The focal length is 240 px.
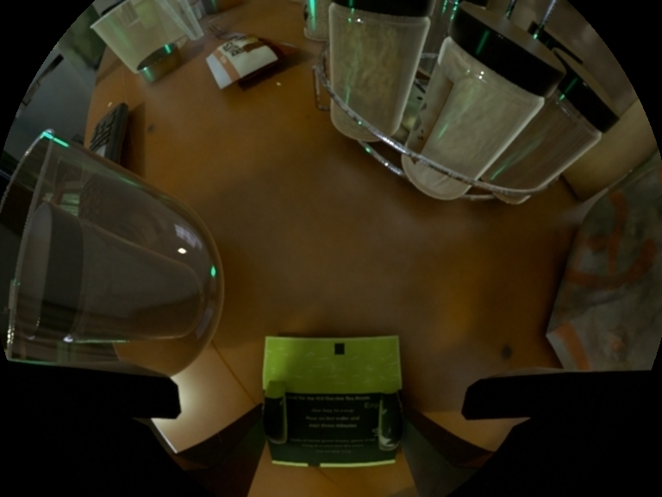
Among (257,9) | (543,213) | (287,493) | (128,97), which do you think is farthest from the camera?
(257,9)

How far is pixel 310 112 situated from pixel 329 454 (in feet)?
0.70

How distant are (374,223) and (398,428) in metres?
0.10

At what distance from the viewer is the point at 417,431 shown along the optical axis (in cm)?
6.9

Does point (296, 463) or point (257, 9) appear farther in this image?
point (257, 9)

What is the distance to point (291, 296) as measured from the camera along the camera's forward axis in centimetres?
11.8

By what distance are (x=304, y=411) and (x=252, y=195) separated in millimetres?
121

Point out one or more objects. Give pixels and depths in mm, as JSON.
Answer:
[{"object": "small round metal container", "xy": [155, 66], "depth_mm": 163}, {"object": "green packet", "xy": [320, 412], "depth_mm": 95}, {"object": "wire spice rack", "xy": [414, 104], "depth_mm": 144}]

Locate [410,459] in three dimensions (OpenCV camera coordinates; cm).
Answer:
(3.4, 9.1, 6.9)

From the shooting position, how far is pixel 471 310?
0.11 metres

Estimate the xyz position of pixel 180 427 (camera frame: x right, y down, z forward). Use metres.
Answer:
(-0.093, 0.111, 0.095)

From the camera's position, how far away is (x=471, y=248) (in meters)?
0.12

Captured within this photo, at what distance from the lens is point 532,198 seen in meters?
0.13

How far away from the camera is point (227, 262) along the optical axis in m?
0.12

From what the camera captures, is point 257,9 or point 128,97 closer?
point 128,97

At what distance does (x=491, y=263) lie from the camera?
0.12 m

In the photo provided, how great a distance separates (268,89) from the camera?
16.1cm

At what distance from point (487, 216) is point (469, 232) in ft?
0.07
